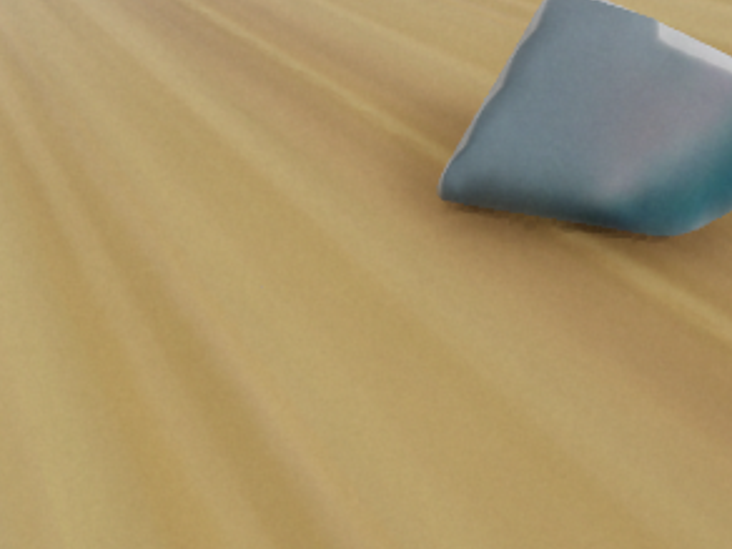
**Can you tell how far the spot at pixel [648, 41] is from the camera?**
~7.6 cm.

**How far off is the spot at pixel [357, 126] from the grey-blue scrap located at [655, 136]?**
~6.2 cm.

**Depth estimate for the grey-blue scrap located at [655, 136], please.**
~7.3 cm.

**How far is the spot at pixel [357, 126] from me, looking through this camera?**
~12.0 cm.

**From where the camera stands, is the spot at pixel [146, 339] or the spot at pixel [63, 246] closer?**
The spot at pixel [146, 339].

**Which one is farther, camera-wise: the spot at pixel [485, 221] or the spot at pixel [683, 309]?**
The spot at pixel [485, 221].

**How far would I have to move to get from the spot at pixel [264, 497] to the spot at pixel [485, 221] in a straight line?**
~5.1 cm.

